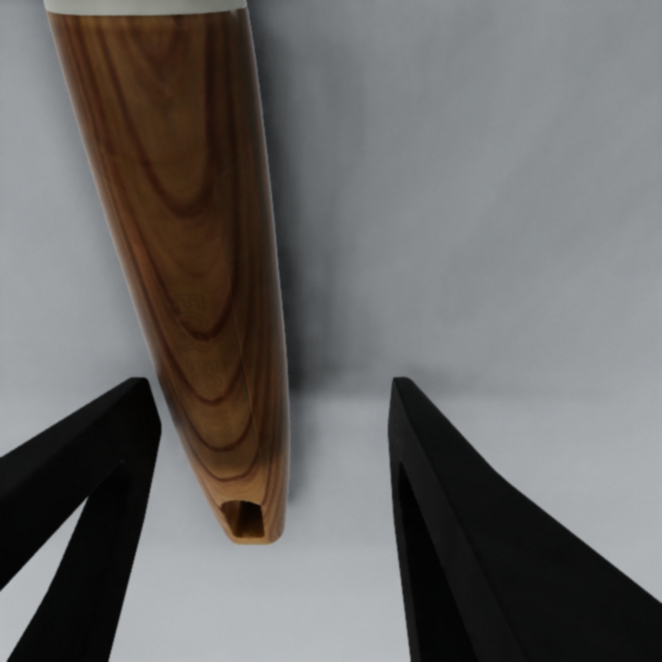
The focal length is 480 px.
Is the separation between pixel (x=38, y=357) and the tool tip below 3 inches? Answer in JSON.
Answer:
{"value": true}
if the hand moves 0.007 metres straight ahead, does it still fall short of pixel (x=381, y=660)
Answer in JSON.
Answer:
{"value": true}
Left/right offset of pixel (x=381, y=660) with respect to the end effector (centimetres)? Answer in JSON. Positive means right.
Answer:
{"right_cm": 3.3}
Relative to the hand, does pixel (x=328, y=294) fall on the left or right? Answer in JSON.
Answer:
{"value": "right"}
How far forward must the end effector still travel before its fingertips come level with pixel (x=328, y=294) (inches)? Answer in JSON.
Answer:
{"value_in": 0.5}
